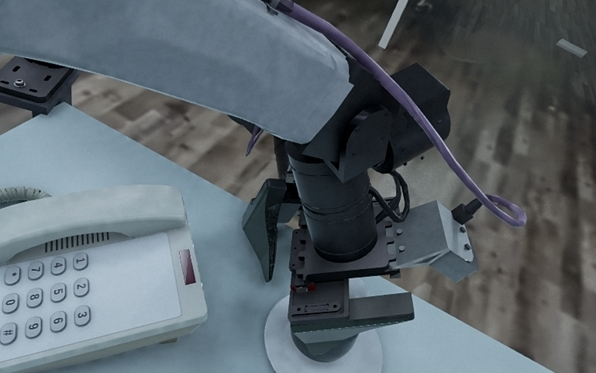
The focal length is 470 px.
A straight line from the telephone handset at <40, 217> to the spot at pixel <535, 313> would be 178 cm long.
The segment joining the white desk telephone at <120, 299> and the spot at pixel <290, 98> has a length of 28 cm.
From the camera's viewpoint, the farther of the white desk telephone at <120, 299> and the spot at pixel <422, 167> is the spot at pixel <422, 167>.
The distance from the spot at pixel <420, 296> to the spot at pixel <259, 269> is 120 cm.
